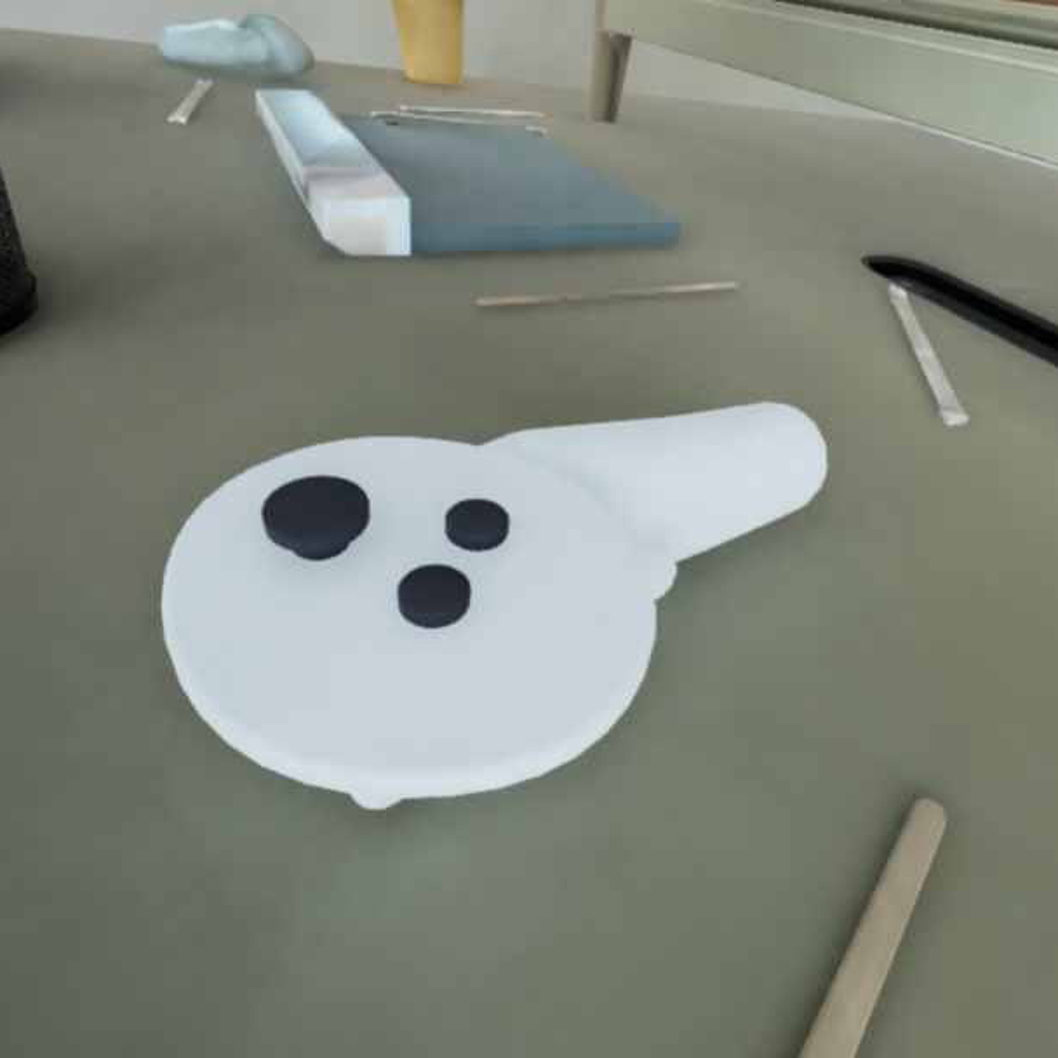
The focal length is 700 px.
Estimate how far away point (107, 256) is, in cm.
27.2
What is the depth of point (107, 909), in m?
0.099
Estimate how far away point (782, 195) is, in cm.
55.4
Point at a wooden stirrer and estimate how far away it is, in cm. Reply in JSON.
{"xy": [877, 933], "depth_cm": 11.0}
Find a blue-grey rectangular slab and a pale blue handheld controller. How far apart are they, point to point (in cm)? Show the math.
Blue-grey rectangular slab: at (364, 211), depth ≈ 30.2 cm
Pale blue handheld controller: at (265, 44), depth ≈ 58.2 cm
Gap across the image ≈ 30.4 cm
Depth gap = 58.2 − 30.2 = 28.0 cm
Straight-line distance = √(gap across the image² + depth gap²) = √(30.4² + 28.0²) = 41.3 cm
